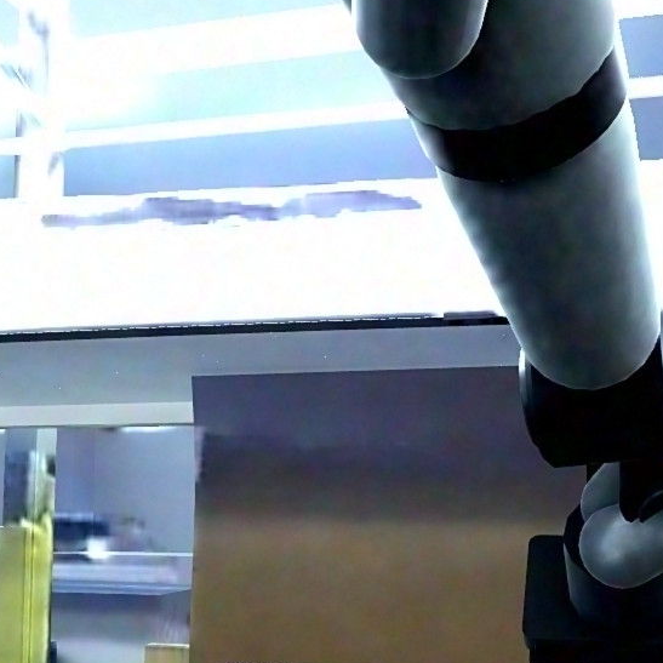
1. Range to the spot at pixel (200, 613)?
approx. 32.9in
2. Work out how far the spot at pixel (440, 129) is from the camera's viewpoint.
approx. 11.5in
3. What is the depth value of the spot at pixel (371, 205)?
approx. 20.0in
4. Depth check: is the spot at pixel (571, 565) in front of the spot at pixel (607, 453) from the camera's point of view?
no
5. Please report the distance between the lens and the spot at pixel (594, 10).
approx. 10.5in
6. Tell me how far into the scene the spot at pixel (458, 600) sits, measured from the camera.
approx. 30.5in
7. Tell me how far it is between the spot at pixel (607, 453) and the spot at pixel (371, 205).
approx. 6.9in
